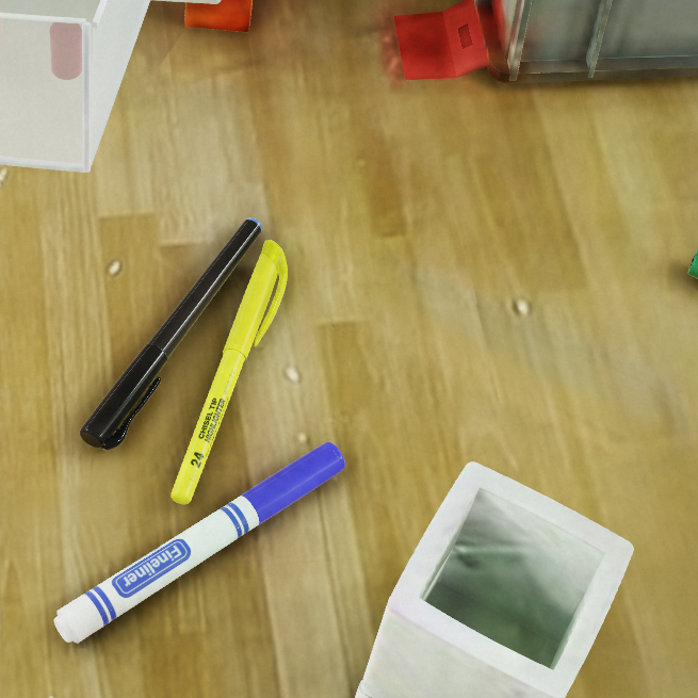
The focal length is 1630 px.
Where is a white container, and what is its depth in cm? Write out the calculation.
Location: (452, 623)
Opposite edges: (402, 573), (582, 663)
Size in the image = √((582 - 402)² + (663 - 573)²) = 201 px
Actual size ≈ 6.8 cm
Depth = focal length · actual size / size in the image = 1630 · 6.8 / 201 = 55.1 cm
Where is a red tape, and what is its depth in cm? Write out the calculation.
Location: (431, 57)
Opposite edges: (400, 52), (481, 32)
Size in the image = √((481 - 400)² + (52 - 32)²) = 83 px
Actual size ≈ 4.3 cm
Depth = focal length · actual size / size in the image = 1630 · 4.3 / 83 = 84.4 cm
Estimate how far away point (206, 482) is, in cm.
68.7
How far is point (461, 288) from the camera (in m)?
0.756
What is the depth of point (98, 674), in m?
0.635
